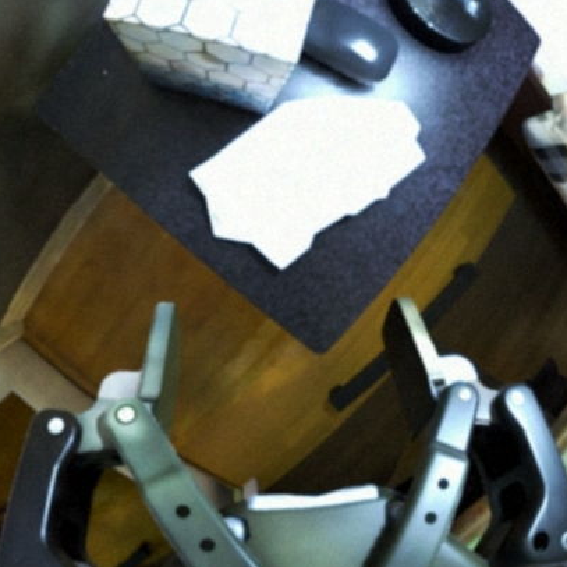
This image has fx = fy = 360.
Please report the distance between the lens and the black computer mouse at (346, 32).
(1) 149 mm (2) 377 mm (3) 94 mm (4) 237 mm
4
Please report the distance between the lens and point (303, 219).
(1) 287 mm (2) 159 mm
1
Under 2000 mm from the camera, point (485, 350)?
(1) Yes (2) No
1
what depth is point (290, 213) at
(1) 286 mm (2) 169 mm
1
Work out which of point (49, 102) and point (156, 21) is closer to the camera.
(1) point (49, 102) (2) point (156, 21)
2
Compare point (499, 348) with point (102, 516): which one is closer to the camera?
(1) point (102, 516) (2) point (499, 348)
1
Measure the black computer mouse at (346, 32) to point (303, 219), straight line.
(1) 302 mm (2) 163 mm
2
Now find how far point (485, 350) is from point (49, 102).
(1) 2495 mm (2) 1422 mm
2
